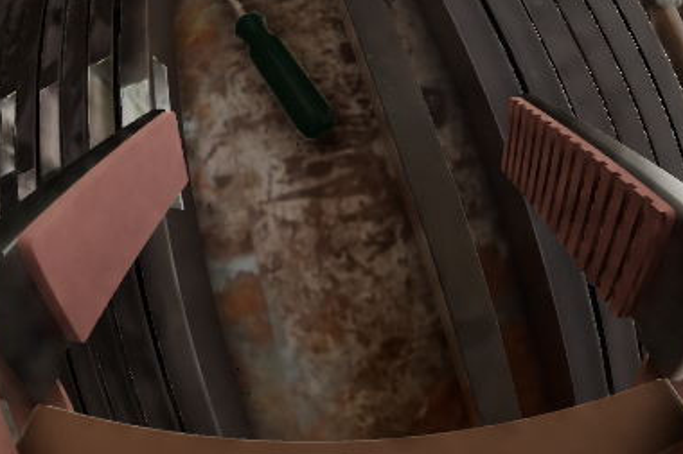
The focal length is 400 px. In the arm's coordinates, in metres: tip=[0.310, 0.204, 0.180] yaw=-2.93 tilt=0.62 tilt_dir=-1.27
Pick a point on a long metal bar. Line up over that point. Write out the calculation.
Long metal bar: pixel (565, 49)
Where the gripper would land: (357, 178)
Error right in the image ≈ 0.107 m
Error up in the image ≈ 0.053 m
Image right, in the arm's axes = (cos(yaw), sin(yaw)) = (cos(-2.93), sin(-2.93)) = (-0.978, -0.210)
Image up, in the arm's axes = (-sin(yaw), cos(yaw)) = (0.210, -0.978)
Move = error right × image right + error up × image up = 0.107 × (-0.978, -0.210) + 0.053 × (0.210, -0.978) = (-0.094, -0.074) m
Goal = tip + move = (0.310, 0.204) + (-0.094, -0.074) = (0.216, 0.130) m
Distance to move = √((-0.094)² + (-0.074)²) = 0.120 m
Lined up before the move (within 0.02 m)? 0.120 ≥ 0.02, so no
